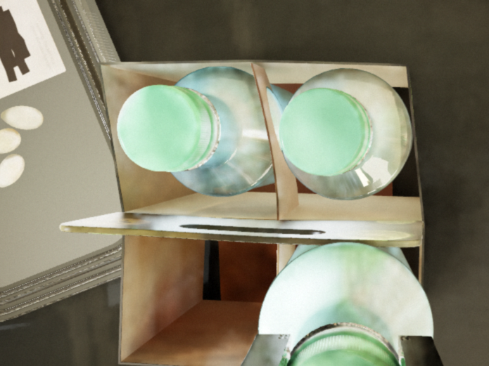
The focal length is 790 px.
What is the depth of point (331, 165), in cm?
22.4
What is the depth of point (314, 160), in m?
0.224
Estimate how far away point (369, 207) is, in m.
0.327
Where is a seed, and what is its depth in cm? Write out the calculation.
Location: (34, 119)
Edges: (1, 117), (43, 117)
Size in the image = 43 - 1 = 42 px
True size ≈ 2.2 cm
Distance from the camera = focal length · true size / size in the image = 790 · 2.2 / 42 = 41.4 cm
